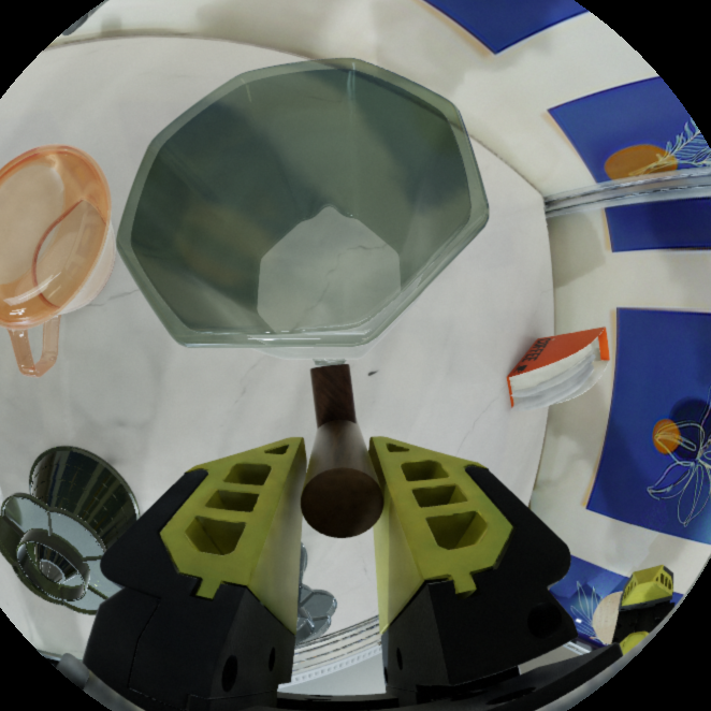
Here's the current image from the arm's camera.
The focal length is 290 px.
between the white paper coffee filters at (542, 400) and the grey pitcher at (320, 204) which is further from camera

the white paper coffee filters

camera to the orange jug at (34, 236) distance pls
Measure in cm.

approximately 6.4 cm

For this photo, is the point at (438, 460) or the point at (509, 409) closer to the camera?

the point at (438, 460)

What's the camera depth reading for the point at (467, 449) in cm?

approximately 35.2 cm

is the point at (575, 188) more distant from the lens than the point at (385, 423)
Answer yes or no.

yes

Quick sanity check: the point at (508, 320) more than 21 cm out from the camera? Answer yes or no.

yes

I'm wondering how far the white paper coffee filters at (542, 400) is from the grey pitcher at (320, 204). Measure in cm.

approximately 41.6 cm

